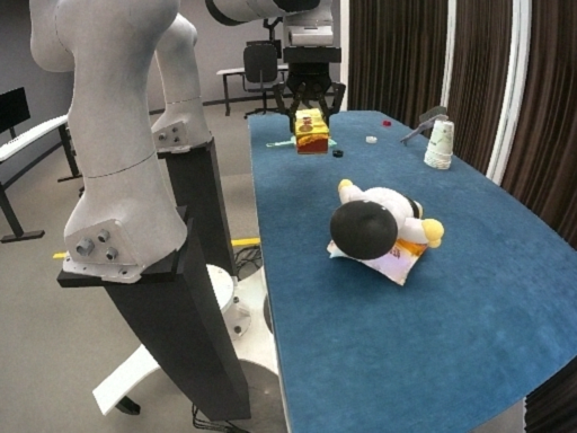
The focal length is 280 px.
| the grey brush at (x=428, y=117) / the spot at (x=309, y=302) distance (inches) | 23.4 |
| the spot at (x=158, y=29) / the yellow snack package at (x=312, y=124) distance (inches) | 12.4 |
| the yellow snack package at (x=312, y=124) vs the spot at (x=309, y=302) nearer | spot at (x=309, y=302) |
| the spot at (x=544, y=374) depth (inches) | 7.2 |
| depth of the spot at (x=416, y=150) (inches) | 29.0 |
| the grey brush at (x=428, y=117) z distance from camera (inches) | 25.2 |
